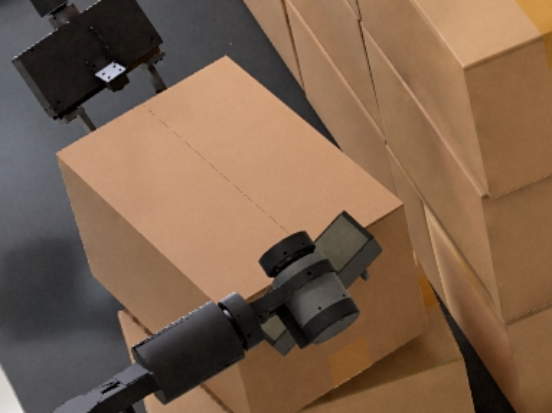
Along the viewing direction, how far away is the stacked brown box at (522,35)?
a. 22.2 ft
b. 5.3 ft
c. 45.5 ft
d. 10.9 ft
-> d
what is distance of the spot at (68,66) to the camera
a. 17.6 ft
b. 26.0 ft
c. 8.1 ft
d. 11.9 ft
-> d
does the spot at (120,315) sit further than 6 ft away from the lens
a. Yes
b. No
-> a
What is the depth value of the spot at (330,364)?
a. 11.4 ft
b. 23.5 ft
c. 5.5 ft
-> a
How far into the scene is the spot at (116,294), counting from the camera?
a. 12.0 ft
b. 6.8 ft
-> a
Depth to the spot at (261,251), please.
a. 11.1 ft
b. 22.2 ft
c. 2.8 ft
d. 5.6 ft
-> a
